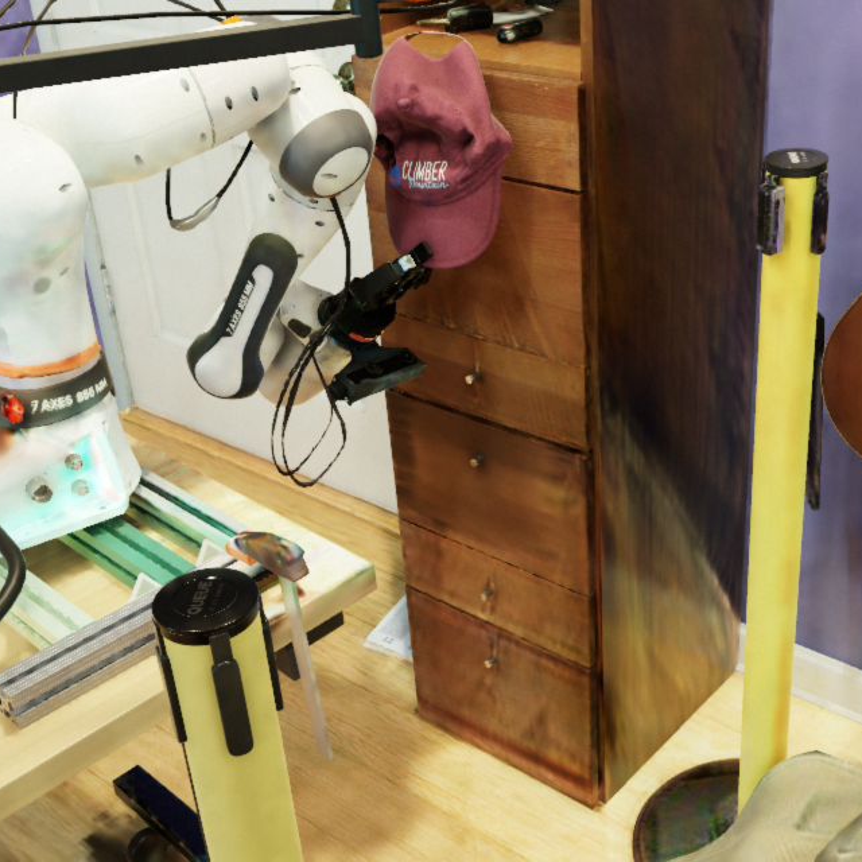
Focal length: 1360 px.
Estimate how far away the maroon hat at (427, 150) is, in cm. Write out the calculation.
True size ≈ 16.3 cm
Edges: (378, 161), (510, 134)
Size in pixels = √((510 - 378)² + (161 - 134)²) = 135 px
Depth = focal length × true size / size in pixels = 1360 × 16.3 / 135 = 164.2 cm
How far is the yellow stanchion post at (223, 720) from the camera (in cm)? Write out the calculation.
True size ≈ 7.1 cm
Edges: (173, 729), (281, 710)
Size in pixels = √((281 - 173)² + (729 - 710)²) = 110 px
Depth = focal length × true size / size in pixels = 1360 × 7.1 / 110 = 87.8 cm
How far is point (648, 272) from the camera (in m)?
1.710
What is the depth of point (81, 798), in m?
2.153
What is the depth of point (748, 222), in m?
1.871
